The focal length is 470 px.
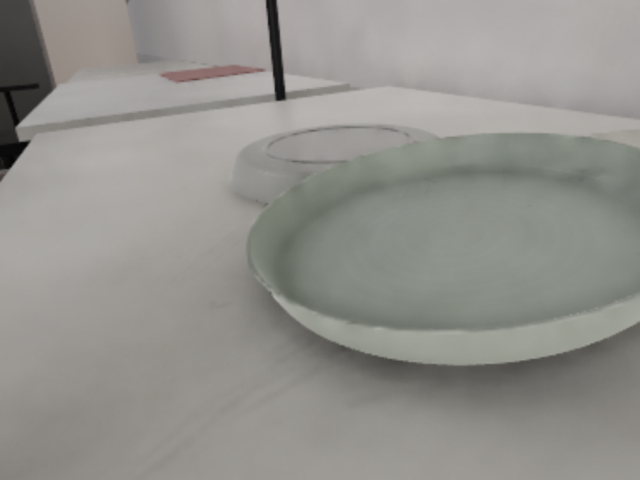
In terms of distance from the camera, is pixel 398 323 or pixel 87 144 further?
pixel 87 144

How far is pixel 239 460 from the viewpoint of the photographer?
0.443ft

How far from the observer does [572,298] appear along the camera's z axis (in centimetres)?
16.1

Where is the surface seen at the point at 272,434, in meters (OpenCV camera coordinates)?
(-0.014, 0.057, 0.142)

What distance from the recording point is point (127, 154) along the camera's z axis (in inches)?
19.64

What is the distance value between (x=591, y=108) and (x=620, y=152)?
0.36m

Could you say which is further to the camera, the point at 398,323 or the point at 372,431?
the point at 398,323

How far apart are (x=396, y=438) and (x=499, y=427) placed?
30 millimetres

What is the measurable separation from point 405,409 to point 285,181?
19.5cm

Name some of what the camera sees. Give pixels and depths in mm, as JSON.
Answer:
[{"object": "green round dish", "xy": [524, 224], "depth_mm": 210}]

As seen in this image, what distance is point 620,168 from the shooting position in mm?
220

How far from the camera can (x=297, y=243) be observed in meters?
0.24

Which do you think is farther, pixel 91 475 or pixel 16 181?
pixel 16 181

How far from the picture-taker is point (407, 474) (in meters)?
0.13

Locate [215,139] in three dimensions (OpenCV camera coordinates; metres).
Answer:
(-0.122, -0.120, 0.539)

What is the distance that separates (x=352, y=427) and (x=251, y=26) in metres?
1.64

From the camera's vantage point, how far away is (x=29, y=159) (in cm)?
51.1

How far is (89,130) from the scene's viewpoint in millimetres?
660
